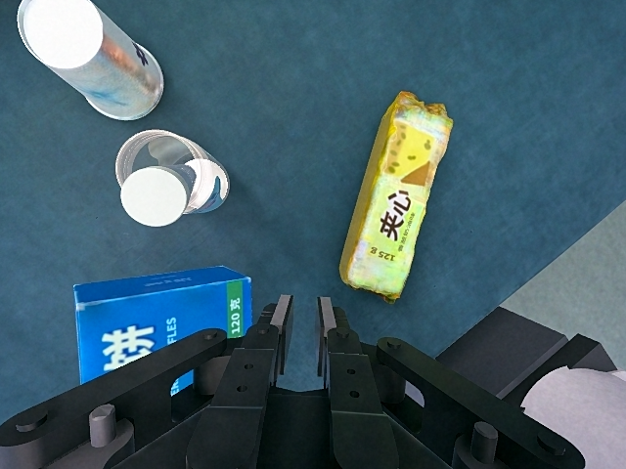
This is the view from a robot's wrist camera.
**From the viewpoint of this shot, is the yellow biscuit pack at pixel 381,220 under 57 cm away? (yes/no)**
yes

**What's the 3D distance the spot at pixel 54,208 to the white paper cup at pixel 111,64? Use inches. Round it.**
Roughly 6 in in a straight line.

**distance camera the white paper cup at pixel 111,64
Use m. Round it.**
Looks like 0.22 m.

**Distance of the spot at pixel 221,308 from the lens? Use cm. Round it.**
Depth: 19 cm.

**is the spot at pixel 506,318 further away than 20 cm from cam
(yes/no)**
yes

